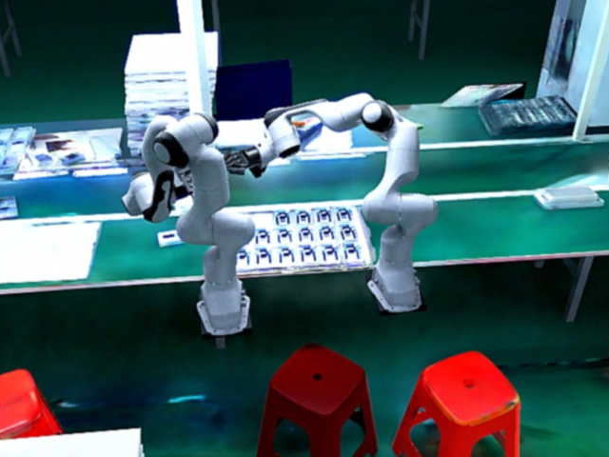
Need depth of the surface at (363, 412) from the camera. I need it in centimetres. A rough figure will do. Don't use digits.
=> Two hundred seventy-five centimetres.
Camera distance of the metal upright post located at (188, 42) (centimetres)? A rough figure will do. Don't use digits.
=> Two hundred fifty-one centimetres.
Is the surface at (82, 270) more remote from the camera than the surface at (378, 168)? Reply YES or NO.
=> NO.
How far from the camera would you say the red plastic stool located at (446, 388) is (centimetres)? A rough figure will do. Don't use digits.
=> Two hundred sixty-one centimetres.
